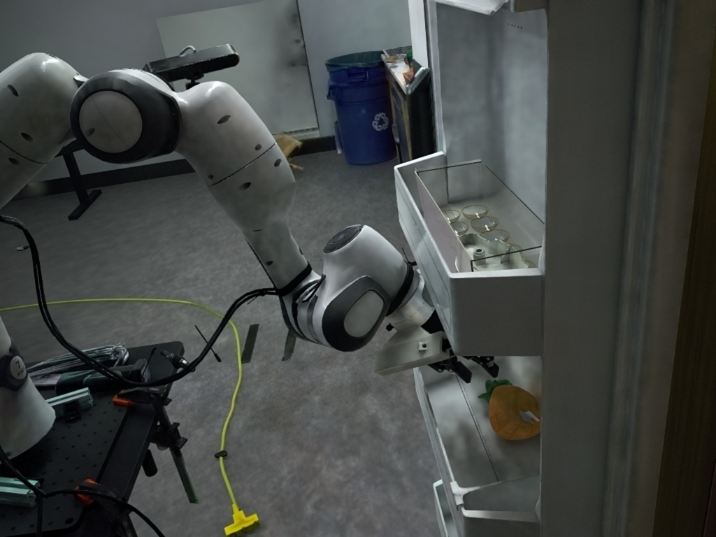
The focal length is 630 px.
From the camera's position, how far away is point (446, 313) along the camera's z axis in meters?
0.673

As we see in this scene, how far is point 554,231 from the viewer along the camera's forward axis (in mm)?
573

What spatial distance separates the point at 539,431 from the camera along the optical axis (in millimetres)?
963

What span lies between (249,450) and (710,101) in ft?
6.687

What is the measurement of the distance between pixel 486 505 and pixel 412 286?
1.026 ft

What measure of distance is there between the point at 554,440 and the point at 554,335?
0.136 m

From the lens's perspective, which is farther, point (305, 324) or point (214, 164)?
point (305, 324)

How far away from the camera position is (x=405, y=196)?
0.875 m

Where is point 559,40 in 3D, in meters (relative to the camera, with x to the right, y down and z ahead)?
(0.160, -0.182, 0.500)

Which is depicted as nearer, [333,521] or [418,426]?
[333,521]

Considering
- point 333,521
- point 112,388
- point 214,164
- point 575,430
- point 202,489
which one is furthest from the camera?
point 202,489

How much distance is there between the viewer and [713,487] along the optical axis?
79.2 centimetres

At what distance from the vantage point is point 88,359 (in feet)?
2.988

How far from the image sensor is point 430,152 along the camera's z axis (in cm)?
155.7

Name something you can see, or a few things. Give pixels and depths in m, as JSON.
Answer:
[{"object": "orange pineapple toy", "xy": [507, 407], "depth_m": 0.962}]

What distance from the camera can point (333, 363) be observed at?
2.776 m

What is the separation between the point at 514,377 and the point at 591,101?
670 millimetres

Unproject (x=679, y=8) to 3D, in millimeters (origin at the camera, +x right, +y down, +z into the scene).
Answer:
(240, -194, 469)
